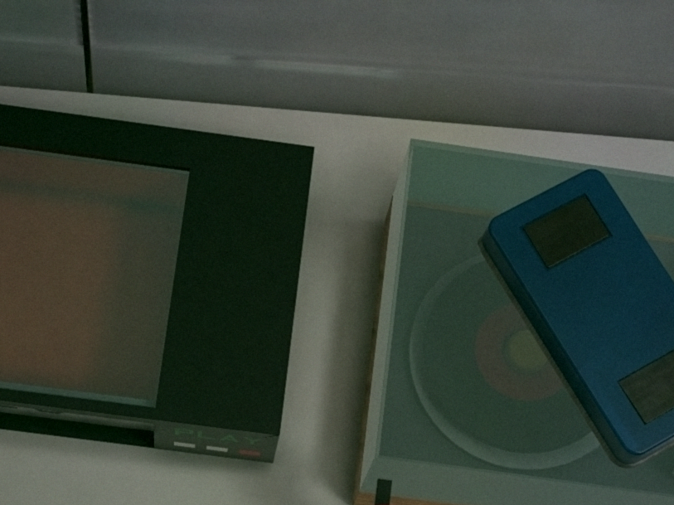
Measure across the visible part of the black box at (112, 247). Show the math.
True span: about 13.9 cm
Opposite edges: (88, 440), (128, 121)
Span in pixels = sqrt((128 - 88)^2 + (440 - 121)^2) = 321 px
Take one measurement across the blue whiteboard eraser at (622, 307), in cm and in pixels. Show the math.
True span: about 5.8 cm
Opposite edges: (545, 356), (671, 277)
Span in pixels = sqrt((671 - 545)^2 + (356 - 277)^2) = 149 px
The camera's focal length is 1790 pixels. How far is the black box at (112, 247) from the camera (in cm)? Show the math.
Distance from the camera = focal length * true span / span in pixels = 1790 * 13.9 / 321 = 77.5 cm
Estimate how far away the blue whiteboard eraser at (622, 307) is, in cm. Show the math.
Distance from the camera = focal length * true span / span in pixels = 1790 * 5.8 / 149 = 69.7 cm
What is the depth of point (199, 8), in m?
0.79
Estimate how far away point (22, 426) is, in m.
0.78
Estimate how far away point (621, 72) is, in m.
0.84
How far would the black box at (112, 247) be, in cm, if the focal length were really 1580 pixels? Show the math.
Distance from the camera = focal length * true span / span in pixels = 1580 * 13.9 / 321 = 68.4 cm
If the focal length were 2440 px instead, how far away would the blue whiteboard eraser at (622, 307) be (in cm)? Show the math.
Distance from the camera = focal length * true span / span in pixels = 2440 * 5.8 / 149 = 95.0 cm
